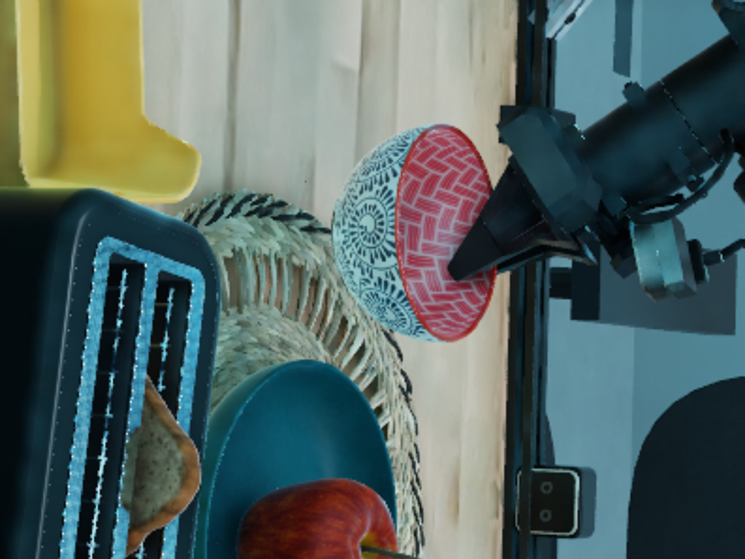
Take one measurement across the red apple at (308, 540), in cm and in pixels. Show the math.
Physical span ≈ 8.7 cm
Opposite edges: (237, 540), (396, 540)
Apparent span = 396 − 237 = 159 px
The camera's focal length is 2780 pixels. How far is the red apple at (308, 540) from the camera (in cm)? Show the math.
Depth = focal length × physical span ÷ apparent span = 2780 × 8.7 ÷ 159 = 152.1 cm
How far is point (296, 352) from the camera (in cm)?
160.1
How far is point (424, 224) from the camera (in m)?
1.570
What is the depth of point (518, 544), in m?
1.815
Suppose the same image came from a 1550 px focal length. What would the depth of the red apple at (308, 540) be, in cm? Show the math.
Depth = focal length × physical span ÷ apparent span = 1550 × 8.7 ÷ 159 = 84.8 cm
